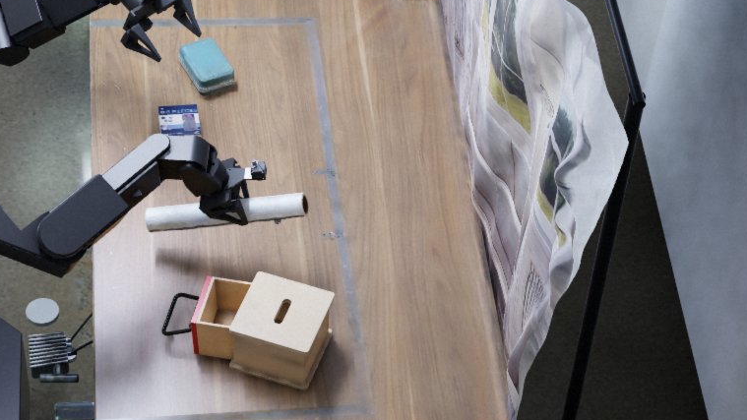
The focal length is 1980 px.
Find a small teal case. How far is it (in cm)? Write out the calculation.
Pixel: (217, 76)
Edges: (189, 78), (224, 55)
Size in pixels = √((224 − 189)² + (78 − 55)²) = 42 px
True size ≈ 8.6 cm
Depth = focal length × true size / size in pixels = 1980 × 8.6 / 42 = 405.4 cm
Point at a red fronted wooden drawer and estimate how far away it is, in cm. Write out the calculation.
Pixel: (215, 330)
Edges: (195, 353), (213, 276)
Size in pixels = √((213 − 195)² + (353 − 276)²) = 79 px
True size ≈ 14.4 cm
Depth = focal length × true size / size in pixels = 1980 × 14.4 / 79 = 360.9 cm
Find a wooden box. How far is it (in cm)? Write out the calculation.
Pixel: (268, 343)
Edges: (266, 379), (295, 281)
Size in pixels = √((295 − 266)² + (379 − 281)²) = 102 px
True size ≈ 18.5 cm
Depth = focal length × true size / size in pixels = 1980 × 18.5 / 102 = 359.1 cm
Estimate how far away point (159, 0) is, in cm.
373.6
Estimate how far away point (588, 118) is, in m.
2.885
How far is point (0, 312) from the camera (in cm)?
474.0
